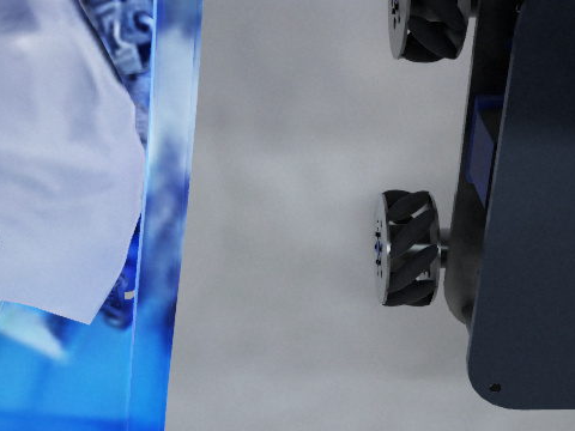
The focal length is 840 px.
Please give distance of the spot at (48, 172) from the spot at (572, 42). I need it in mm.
461 millimetres
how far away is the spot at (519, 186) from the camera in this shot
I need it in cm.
75.7 centimetres
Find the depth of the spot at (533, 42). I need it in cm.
68.7 centimetres
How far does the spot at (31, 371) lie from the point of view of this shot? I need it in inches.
17.7 inches
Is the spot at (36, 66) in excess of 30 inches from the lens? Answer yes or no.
no
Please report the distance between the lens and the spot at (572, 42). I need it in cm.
68.7 centimetres
